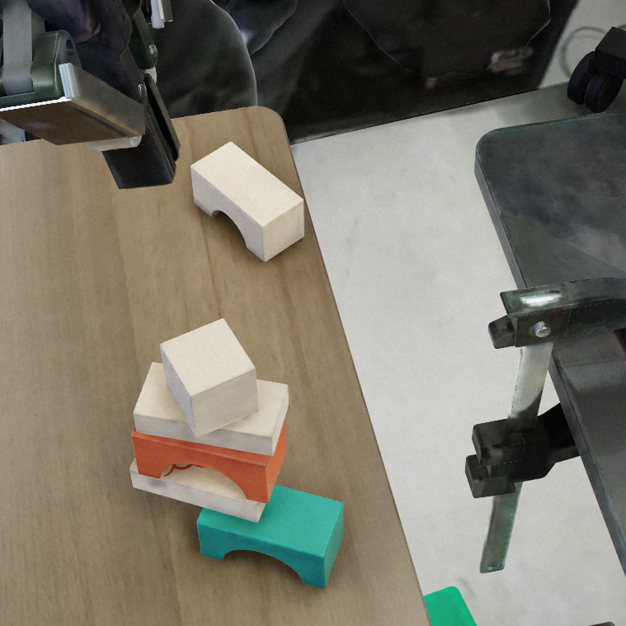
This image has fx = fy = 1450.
> Range to the natural arch block at pixel x=213, y=181?
[1] 77.4 cm
[2] 124.9 cm
1
> How far is point x=505, y=570 from where the picture was taken?
[1] 550.2 cm
[2] 144.7 cm
[3] 1072.7 cm
[4] 282.2 cm
2
> Checking: how far is the green arch block at pixel x=284, y=519 from my camera right now?
[1] 114.8 cm
[2] 64.0 cm
2
> What distance separates the natural flat block at pixel x=157, y=413 from the camera?
[1] 39.0 cm
[2] 60.3 cm
2
